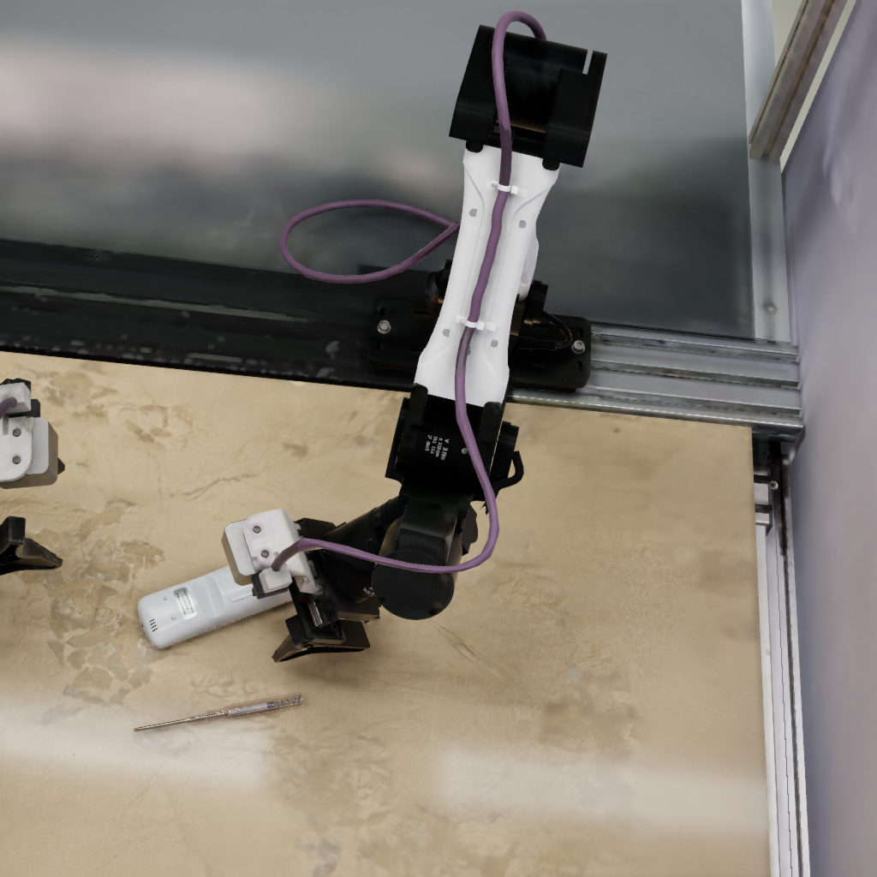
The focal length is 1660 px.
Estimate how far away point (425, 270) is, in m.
1.548
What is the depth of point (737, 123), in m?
1.676
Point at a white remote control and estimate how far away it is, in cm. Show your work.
Position in the image: (183, 611)
Edges: (203, 575), (221, 626)
Apparent size = sqrt((221 - 203)^2 + (626 - 575)^2) = 54 px
Real size ≈ 4.5 cm
Distance from the camera = focal length * real size / apparent size = 1660 * 4.5 / 54 = 138.3 cm
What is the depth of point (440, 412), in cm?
115.8
